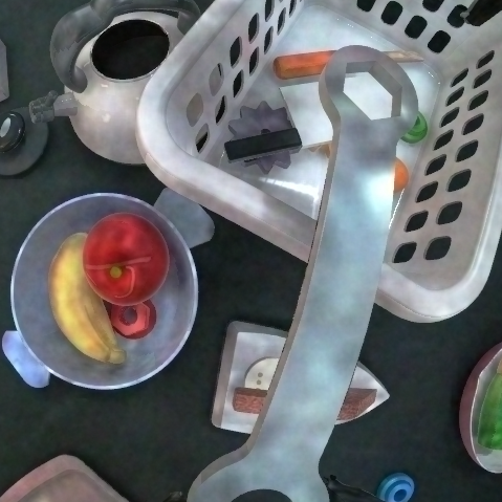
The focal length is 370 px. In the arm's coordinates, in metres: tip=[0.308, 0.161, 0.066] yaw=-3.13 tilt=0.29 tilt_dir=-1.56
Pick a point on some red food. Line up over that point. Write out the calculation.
Red food: at (126, 246)
Where the gripper would land: (233, 401)
Offset right in the image ≈ -0.063 m
Offset up in the image ≈ 0.097 m
Image right, in the arm's axes = (cos(yaw), sin(yaw)) = (cos(-3.13), sin(-3.13)) = (-1.000, -0.012)
Image up, in the arm's axes = (-sin(yaw), cos(yaw)) = (0.012, -1.000)
Move = offset right × image right + offset up × image up = -0.063 × (-1.000, -0.012) + 0.097 × (0.012, -1.000) = (0.064, -0.096) m
Goal = tip + move = (0.308, 0.161) + (0.064, -0.096) = (0.372, 0.065) m
Length of the move = √(0.064² + (-0.096)²) = 0.115 m
Lined up before moving (within 0.02 m)? 0.115 ≥ 0.02, so no
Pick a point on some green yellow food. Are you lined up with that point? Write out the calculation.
Green yellow food: at (497, 415)
Where the gripper would land: (233, 401)
Offset right in the image ≈ 0.217 m
Offset up in the image ≈ -0.039 m
Image right, in the arm's axes = (cos(yaw), sin(yaw)) = (cos(-3.13), sin(-3.13)) = (-1.000, -0.012)
Image up, in the arm's axes = (-sin(yaw), cos(yaw)) = (0.012, -1.000)
Move = offset right × image right + offset up × image up = 0.217 × (-1.000, -0.012) + (-0.039) × (0.012, -1.000) = (-0.217, 0.036) m
Goal = tip + move = (0.308, 0.161) + (-0.217, 0.036) = (0.091, 0.197) m
Length of the move = √((-0.217)² + 0.036²) = 0.220 m
Lined up (within 0.02 m)? 0.220 ≥ 0.02, so no
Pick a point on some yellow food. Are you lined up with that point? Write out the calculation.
Yellow food: at (71, 290)
Where the gripper would land: (233, 401)
Offset right in the image ≈ -0.104 m
Offset up in the image ≈ 0.071 m
Image right, in the arm's axes = (cos(yaw), sin(yaw)) = (cos(-3.13), sin(-3.13)) = (-1.000, -0.012)
Image up, in the arm's axes = (-sin(yaw), cos(yaw)) = (0.012, -1.000)
Move = offset right × image right + offset up × image up = -0.104 × (-1.000, -0.012) + 0.071 × (0.012, -1.000) = (0.105, -0.070) m
Goal = tip + move = (0.308, 0.161) + (0.105, -0.070) = (0.413, 0.091) m
Length of the move = √(0.105² + (-0.070)²) = 0.126 m
Lined up (within 0.02 m)? 0.126 ≥ 0.02, so no
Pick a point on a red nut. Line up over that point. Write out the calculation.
Red nut: at (146, 321)
Where the gripper would land: (233, 401)
Offset right in the image ≈ -0.058 m
Offset up in the image ≈ 0.053 m
Image right, in the arm's axes = (cos(yaw), sin(yaw)) = (cos(-3.13), sin(-3.13)) = (-1.000, -0.012)
Image up, in the arm's axes = (-sin(yaw), cos(yaw)) = (0.012, -1.000)
Move = offset right × image right + offset up × image up = -0.058 × (-1.000, -0.012) + 0.053 × (0.012, -1.000) = (0.059, -0.052) m
Goal = tip + move = (0.308, 0.161) + (0.059, -0.052) = (0.367, 0.109) m
Length of the move = √(0.059² + (-0.052)²) = 0.079 m
Lined up before moving (within 0.02 m)? 0.079 ≥ 0.02, so no
